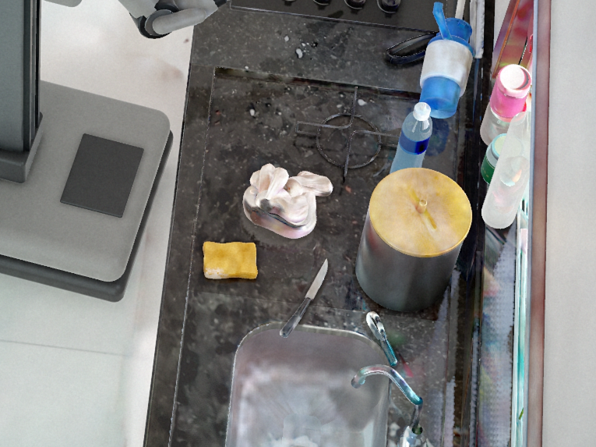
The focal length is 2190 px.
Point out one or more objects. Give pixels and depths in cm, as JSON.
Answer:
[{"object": "crumpled cloth", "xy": [296, 210], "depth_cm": 422.4}, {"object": "round wooden lid", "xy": [419, 224], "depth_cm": 404.6}, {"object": "metal burner grate", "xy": [297, 125], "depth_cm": 435.9}]

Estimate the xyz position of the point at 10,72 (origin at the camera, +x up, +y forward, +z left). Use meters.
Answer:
(0.328, 4.749, 0.625)

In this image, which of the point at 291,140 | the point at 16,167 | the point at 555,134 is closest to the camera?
the point at 555,134

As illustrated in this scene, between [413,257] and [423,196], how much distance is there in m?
0.127

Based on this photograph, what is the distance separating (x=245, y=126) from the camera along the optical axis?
14.379 ft

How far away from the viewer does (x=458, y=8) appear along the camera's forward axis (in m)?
4.496

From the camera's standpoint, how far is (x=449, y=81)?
436.5 cm

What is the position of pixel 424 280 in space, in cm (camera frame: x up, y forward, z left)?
(-10.7, 409.7, -23.7)

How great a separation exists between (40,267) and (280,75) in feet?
3.052

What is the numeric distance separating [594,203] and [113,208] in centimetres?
210.8

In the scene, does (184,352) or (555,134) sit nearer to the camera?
(555,134)

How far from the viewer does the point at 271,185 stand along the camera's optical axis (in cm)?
421.8

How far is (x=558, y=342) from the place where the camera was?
327.3 centimetres

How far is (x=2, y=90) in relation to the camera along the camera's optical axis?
481.4 centimetres

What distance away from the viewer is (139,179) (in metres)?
5.113

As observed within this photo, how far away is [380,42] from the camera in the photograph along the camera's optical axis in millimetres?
4505

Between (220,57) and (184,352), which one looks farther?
(220,57)

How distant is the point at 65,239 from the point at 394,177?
1.160m
